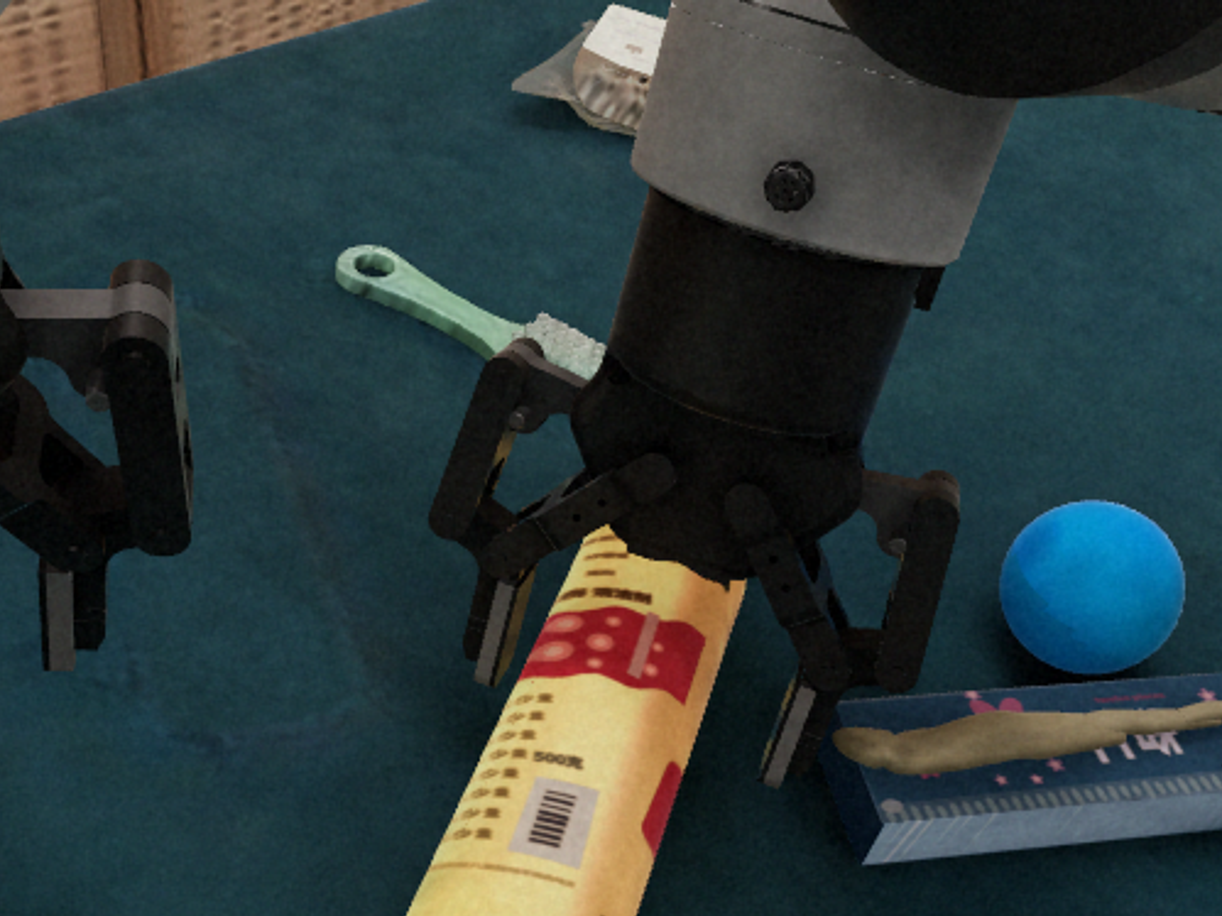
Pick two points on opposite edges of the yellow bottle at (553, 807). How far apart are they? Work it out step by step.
True size ≈ 5.5 cm
Edge pixels: (473, 774), (656, 850)
Size in pixels = sqrt((656 - 473)^2 + (850 - 774)^2) = 198 px
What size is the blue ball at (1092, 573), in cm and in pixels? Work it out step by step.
True size ≈ 6.1 cm
Edge pixels: (1092, 502), (1092, 673)
Size in pixels = 673 - 502 = 171 px
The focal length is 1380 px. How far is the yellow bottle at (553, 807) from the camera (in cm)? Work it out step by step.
Depth = focal length * true size / size in pixels = 1380 * 5.5 / 198 = 38.3 cm
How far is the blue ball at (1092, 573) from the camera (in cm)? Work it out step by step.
Depth = focal length * true size / size in pixels = 1380 * 6.1 / 171 = 49.2 cm
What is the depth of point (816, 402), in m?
0.345
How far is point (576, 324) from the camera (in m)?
0.620
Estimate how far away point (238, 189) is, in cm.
65.4
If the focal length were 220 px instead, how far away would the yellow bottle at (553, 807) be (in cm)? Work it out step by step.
Depth = focal length * true size / size in pixels = 220 * 5.5 / 198 = 6.1 cm
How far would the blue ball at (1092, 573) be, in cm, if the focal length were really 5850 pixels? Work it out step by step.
Depth = focal length * true size / size in pixels = 5850 * 6.1 / 171 = 208.7 cm
